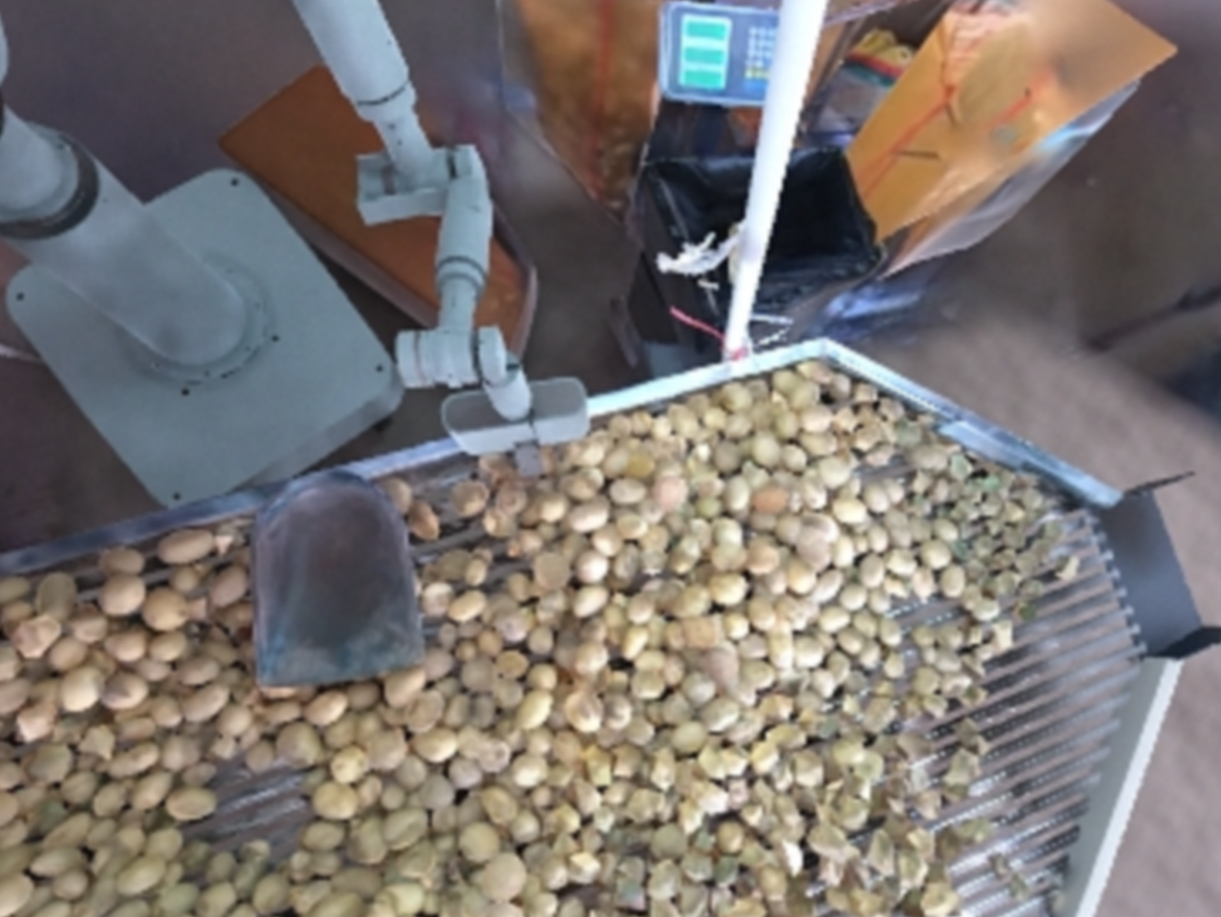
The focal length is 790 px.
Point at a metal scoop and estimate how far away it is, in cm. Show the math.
Position in the image: (301, 584)
Opposite edges: (316, 472), (342, 680)
Apparent size = √((342 − 316)² + (680 − 472)²) = 210 px
Actual size ≈ 25.4 cm
Depth = focal length × actual size / apparent size = 790 × 25.4 / 210 = 95.6 cm
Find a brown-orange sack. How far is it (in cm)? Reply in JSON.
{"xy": [608, 96], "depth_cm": 167.3}
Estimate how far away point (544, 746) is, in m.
1.005
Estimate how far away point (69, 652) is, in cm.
89.3
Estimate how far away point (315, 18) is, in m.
0.758
